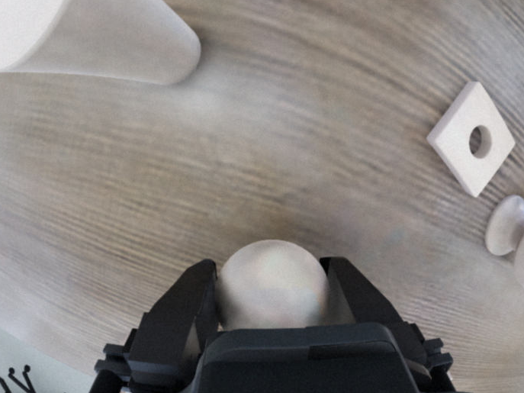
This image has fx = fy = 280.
The gripper must shift which way to line up with the wooden square block near (451,144), left or right?
Right.
Relative to the claw's center line in the wrist camera, how far up or down is the wooden square block near (451,144)?
Up: 56 mm.
Determine if the end effector, advanced 10 mm along its pointing direction, would still be short of the wooden square block near (451,144). Reply YES or NO.
YES.
